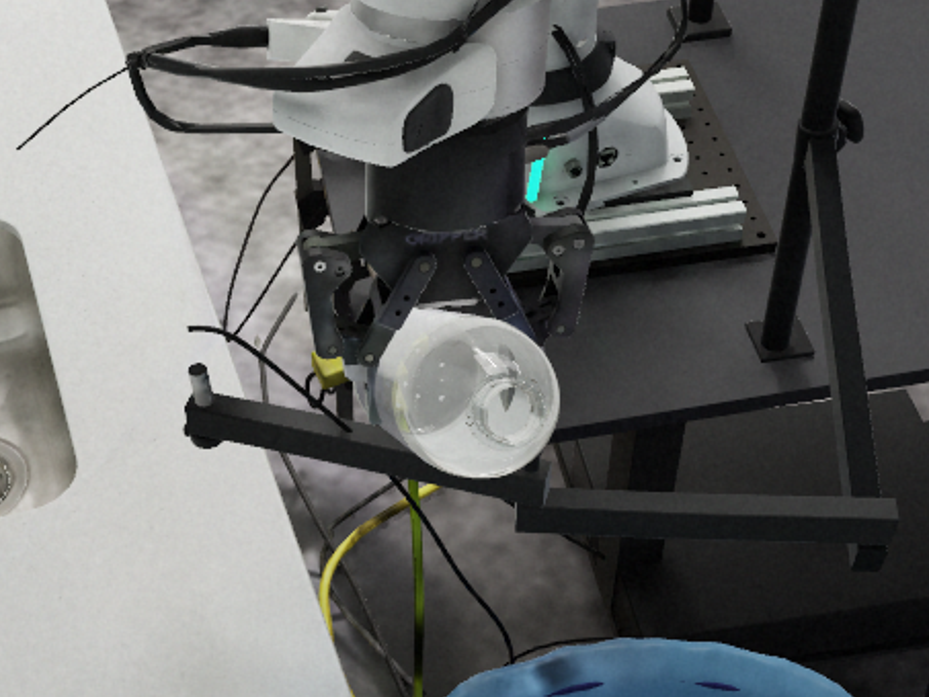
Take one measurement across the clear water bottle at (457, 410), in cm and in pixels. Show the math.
True span ≈ 7.0 cm
Endpoints: (428, 463), (507, 323)
Span in the image = √((507 − 428)² + (463 − 323)²) = 161 px
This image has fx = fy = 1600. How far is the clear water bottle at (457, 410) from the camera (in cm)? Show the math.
Depth = focal length × true span / span in the image = 1600 × 7.0 / 161 = 69.6 cm
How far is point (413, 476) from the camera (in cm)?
109.2
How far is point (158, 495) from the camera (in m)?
1.30
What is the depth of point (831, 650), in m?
2.10
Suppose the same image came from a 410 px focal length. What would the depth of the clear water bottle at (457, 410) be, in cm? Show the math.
Depth = focal length × true span / span in the image = 410 × 7.0 / 161 = 17.8 cm
